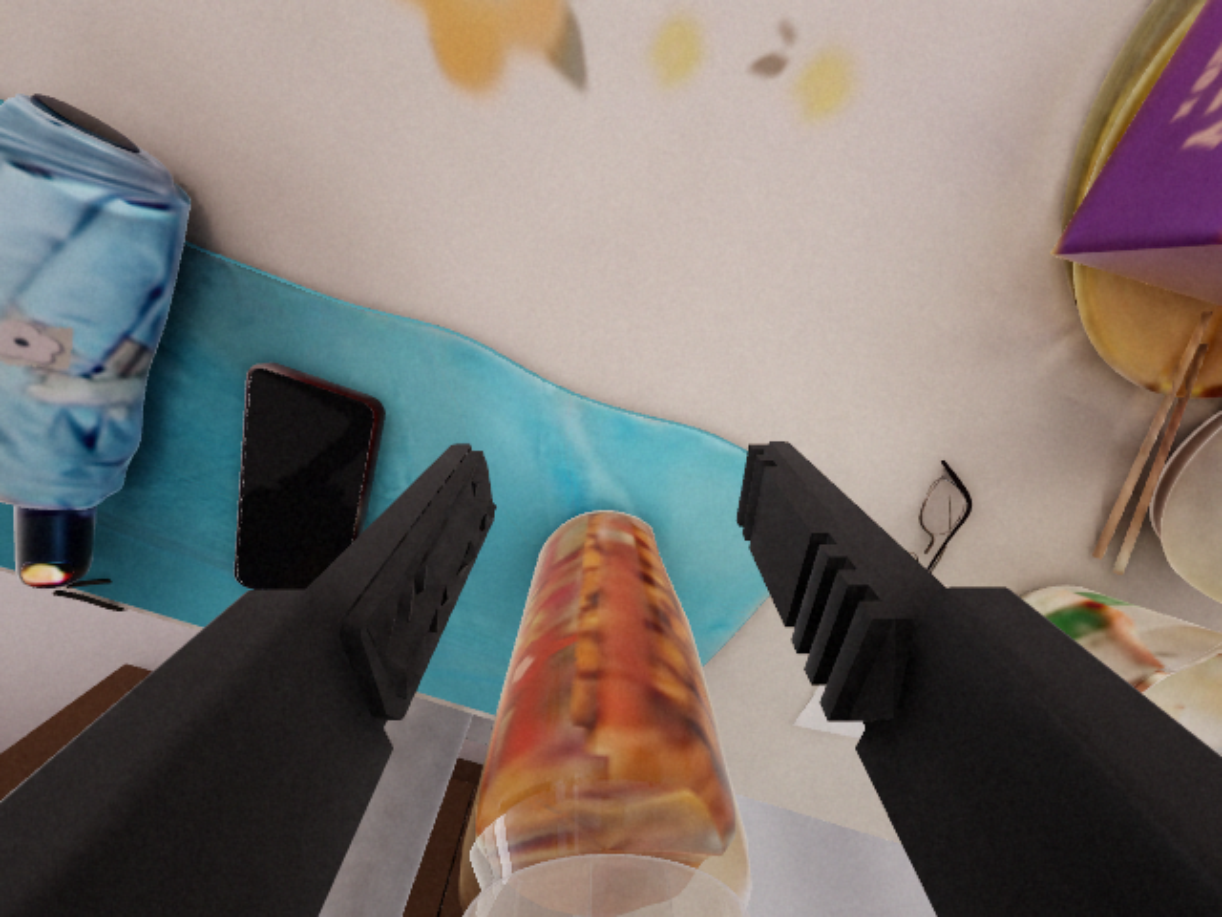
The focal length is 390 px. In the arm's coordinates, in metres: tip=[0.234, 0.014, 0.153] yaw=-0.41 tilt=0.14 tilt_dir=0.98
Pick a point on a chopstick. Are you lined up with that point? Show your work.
Chopstick: at (1188, 356)
Going straight down, the gripper lands at: (608, 365)
Error right in the picture ≈ 0.344 m
Error up in the picture ≈ 0.001 m
Picture right, in the arm's axes = (cos(yaw), sin(yaw)) = (cos(-0.41), sin(-0.41)) = (0.917, -0.399)
Picture up, in the arm's axes = (-sin(yaw), cos(yaw)) = (0.399, 0.917)
Move = error right · picture right + error up · picture up = 0.344 · (0.917, -0.399) + 0.001 · (0.399, 0.917) = (0.316, -0.136) m
Target = tip + move = (0.234, 0.014) + (0.316, -0.136) = (0.550, -0.122) m
Distance to move = √(0.316² + (-0.136)²) = 0.344 m
Lined up (within 0.02 m)? 0.344 ≥ 0.02, so no
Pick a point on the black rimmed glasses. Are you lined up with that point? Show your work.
Black rimmed glasses: at (942, 518)
Going straight down, the gripper lands at: (608, 365)
Error right in the picture ≈ 0.241 m
Error up in the picture ≈ -0.112 m
Picture right, in the arm's axes = (cos(yaw), sin(yaw)) = (cos(-0.41), sin(-0.41)) = (0.917, -0.399)
Picture up, in the arm's axes = (-sin(yaw), cos(yaw)) = (0.399, 0.917)
Move = error right · picture right + error up · picture up = 0.241 · (0.917, -0.399) + (-0.112) · (0.399, 0.917) = (0.176, -0.199) m
Target = tip + move = (0.234, 0.014) + (0.176, -0.199) = (0.410, -0.185) m
Distance to move = √(0.176² + (-0.199)²) = 0.266 m
Lined up (within 0.02 m)? 0.266 ≥ 0.02, so no
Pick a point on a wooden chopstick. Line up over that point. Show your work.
Wooden chopstick: at (1180, 409)
Going straight down, the gripper lands at: (608, 365)
Error right in the picture ≈ 0.361 m
Error up in the picture ≈ -0.032 m
Picture right, in the arm's axes = (cos(yaw), sin(yaw)) = (cos(-0.41), sin(-0.41)) = (0.917, -0.399)
Picture up, in the arm's axes = (-sin(yaw), cos(yaw)) = (0.399, 0.917)
Move = error right · picture right + error up · picture up = 0.361 · (0.917, -0.399) + (-0.032) · (0.399, 0.917) = (0.318, -0.173) m
Target = tip + move = (0.234, 0.014) + (0.318, -0.173) = (0.552, -0.159) m
Distance to move = √(0.318² + (-0.173)²) = 0.362 m
Lined up before moving (within 0.02 m)? 0.362 ≥ 0.02, so no
